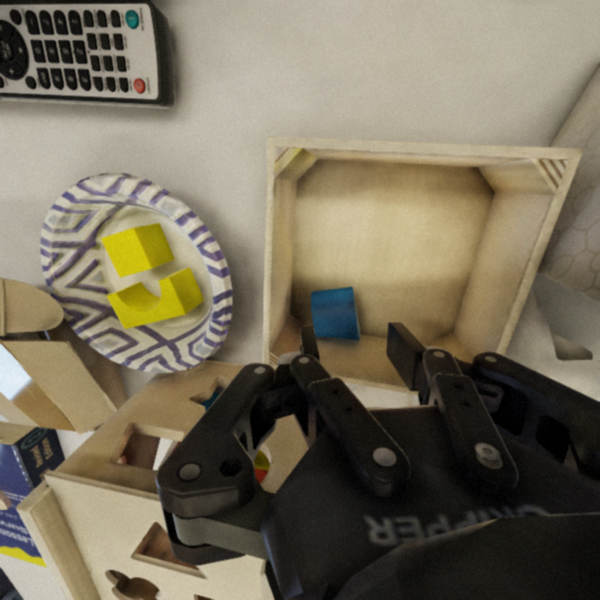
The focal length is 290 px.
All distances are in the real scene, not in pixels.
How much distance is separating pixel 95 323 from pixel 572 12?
35.9 centimetres

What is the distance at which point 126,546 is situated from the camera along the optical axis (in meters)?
0.166

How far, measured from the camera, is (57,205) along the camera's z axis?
0.199m

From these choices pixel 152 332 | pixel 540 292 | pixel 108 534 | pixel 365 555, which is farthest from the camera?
pixel 152 332

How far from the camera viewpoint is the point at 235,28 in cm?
17.6

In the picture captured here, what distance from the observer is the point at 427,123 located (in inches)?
6.85

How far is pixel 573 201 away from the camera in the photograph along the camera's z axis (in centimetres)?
13.1

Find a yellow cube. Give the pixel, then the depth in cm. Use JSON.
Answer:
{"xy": [142, 247], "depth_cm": 20.6}

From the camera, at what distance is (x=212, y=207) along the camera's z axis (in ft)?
0.717

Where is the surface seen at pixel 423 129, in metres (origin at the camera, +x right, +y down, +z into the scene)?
(0.074, -0.102, 0.176)

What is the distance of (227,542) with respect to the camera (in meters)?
0.071

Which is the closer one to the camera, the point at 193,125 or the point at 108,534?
the point at 108,534

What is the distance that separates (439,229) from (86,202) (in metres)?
0.236

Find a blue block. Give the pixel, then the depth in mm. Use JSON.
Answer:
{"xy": [336, 306], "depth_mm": 209}

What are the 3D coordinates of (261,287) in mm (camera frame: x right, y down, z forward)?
(-31, -10, 234)

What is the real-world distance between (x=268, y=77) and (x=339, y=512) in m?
0.220

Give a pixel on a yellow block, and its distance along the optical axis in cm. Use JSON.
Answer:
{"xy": [178, 296], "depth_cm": 21.4}

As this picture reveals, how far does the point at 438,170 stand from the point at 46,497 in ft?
0.941

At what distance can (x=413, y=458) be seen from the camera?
0.254 feet

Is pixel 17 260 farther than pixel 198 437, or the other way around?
pixel 17 260
